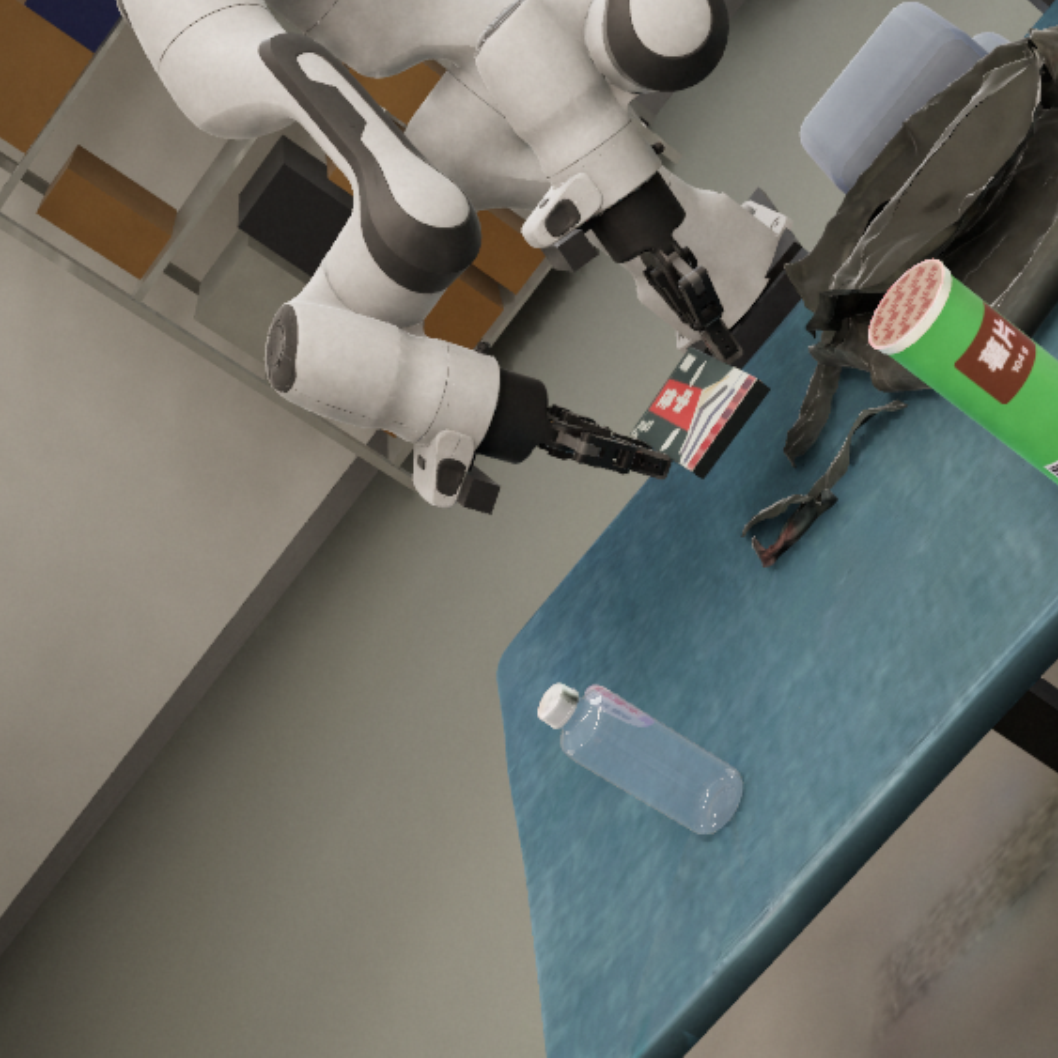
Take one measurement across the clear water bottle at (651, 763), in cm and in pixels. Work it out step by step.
Real size: about 5.7 cm
Opposite edges: (633, 794), (672, 729)
Size in pixels = sqrt((672 - 633)^2 + (794 - 729)^2) = 76 px
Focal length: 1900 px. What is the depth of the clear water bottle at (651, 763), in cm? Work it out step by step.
Depth = focal length * real size / size in pixels = 1900 * 5.7 / 76 = 142.5 cm
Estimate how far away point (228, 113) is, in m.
1.581
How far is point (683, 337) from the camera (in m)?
2.103
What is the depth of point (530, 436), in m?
1.576
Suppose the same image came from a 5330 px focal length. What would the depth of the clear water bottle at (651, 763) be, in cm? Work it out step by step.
Depth = focal length * real size / size in pixels = 5330 * 5.7 / 76 = 399.8 cm
